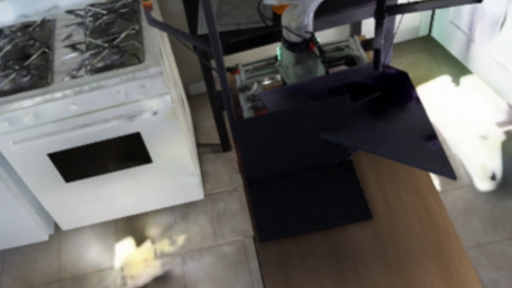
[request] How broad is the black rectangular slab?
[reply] 37 cm
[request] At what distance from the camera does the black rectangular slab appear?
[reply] 192 cm
